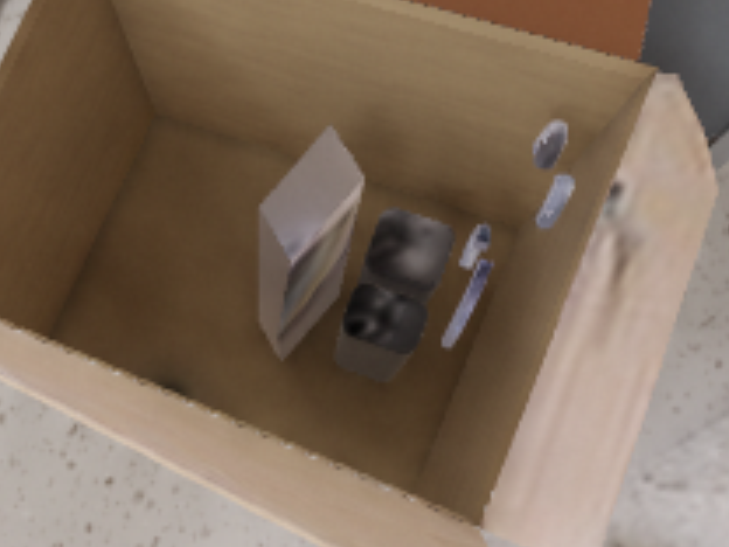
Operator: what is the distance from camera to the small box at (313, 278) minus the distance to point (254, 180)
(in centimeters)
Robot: -21.6cm.
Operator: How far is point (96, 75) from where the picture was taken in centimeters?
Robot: 71.8cm.
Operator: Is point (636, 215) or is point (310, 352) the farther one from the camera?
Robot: Point (310, 352).
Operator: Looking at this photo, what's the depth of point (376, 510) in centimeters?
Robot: 44.8cm.
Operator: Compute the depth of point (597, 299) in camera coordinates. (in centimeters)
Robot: 55.1cm.
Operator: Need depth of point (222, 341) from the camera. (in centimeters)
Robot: 85.1cm.
